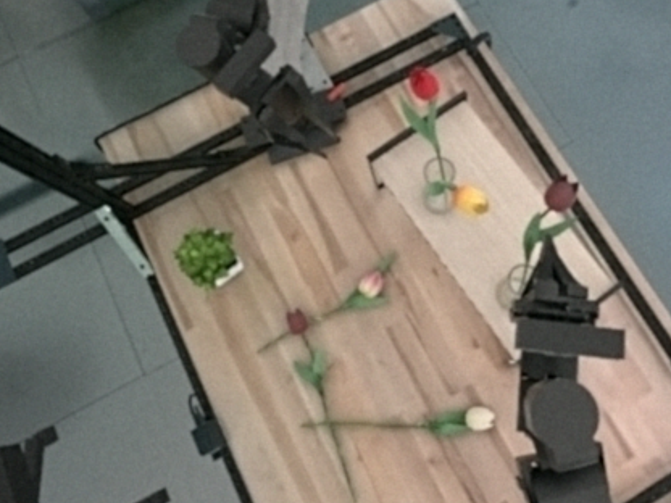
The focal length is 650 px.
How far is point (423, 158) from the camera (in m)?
1.103
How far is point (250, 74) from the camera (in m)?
0.813
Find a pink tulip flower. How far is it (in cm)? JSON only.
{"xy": [373, 278], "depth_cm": 115.8}
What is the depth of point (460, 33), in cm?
131.6
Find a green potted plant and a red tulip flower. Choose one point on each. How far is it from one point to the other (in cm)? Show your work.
Green potted plant: at (210, 253), depth ≈ 105.5 cm
Red tulip flower: at (423, 91), depth ≈ 81.3 cm
Gap in the image plane ≈ 41.7 cm
Depth gap = 105.5 − 81.3 = 24.2 cm
Total distance = √(gap in the image plane² + depth gap²) = √(41.7² + 24.2²) = 48.2 cm
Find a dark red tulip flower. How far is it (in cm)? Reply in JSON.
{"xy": [294, 324], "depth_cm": 112.5}
